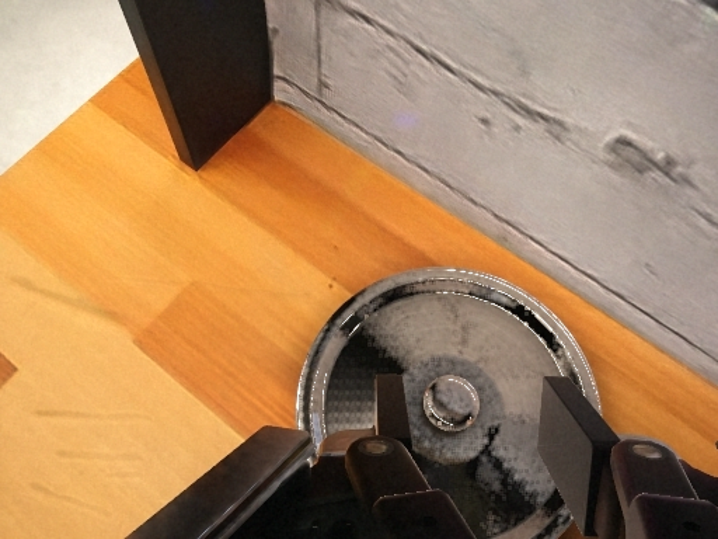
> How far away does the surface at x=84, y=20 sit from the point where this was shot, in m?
Approx. 1.03 m.
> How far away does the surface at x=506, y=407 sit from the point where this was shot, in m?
Approx. 0.20 m.
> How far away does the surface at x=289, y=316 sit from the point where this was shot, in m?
Approx. 0.22 m.
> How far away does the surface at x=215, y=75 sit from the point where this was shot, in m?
Approx. 0.21 m.
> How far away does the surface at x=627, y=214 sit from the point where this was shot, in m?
Approx. 0.18 m.
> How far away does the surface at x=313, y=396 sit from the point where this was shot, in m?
Approx. 0.20 m.
